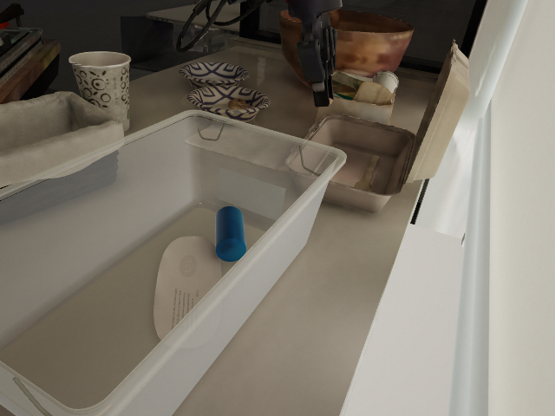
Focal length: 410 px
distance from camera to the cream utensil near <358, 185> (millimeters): 590
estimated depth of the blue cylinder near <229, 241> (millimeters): 417
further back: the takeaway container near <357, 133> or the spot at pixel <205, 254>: takeaway container near <357, 133>
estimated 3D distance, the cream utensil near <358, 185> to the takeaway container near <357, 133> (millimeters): 146
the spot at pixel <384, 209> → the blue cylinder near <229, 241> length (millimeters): 235
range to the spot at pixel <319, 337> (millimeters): 364
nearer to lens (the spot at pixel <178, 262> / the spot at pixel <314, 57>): spot at pixel <178, 262>
